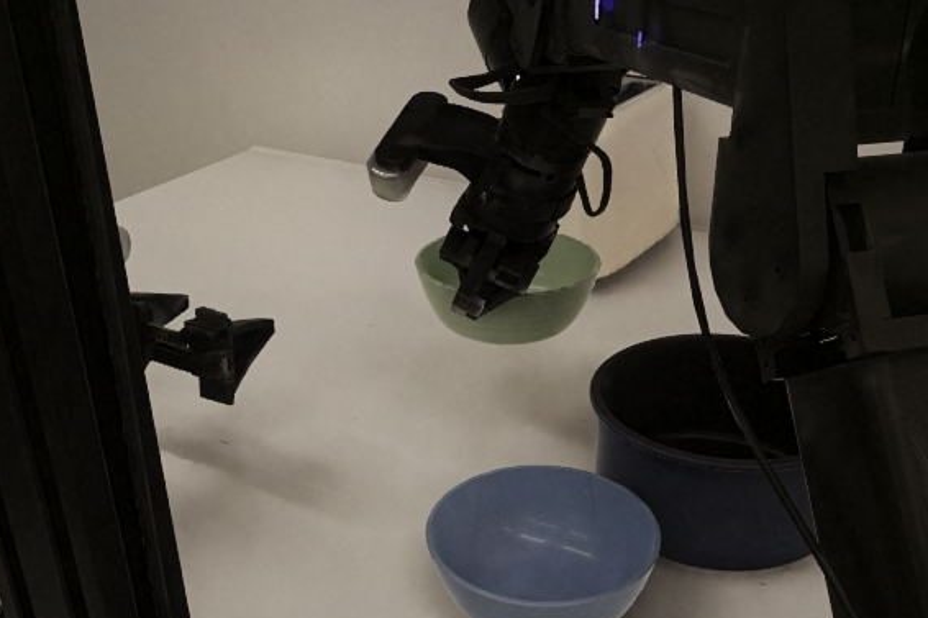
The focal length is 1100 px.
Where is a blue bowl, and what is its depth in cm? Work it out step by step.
Pixel: (538, 530)
Endpoints: (431, 555), (658, 555)
Apparent size = 658 - 431 = 227 px
Real size ≈ 13.1 cm
Depth = focal length * real size / apparent size = 1100 * 13.1 / 227 = 63.5 cm
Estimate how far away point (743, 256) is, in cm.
37.0
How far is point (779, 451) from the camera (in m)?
0.78
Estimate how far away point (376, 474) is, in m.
0.79
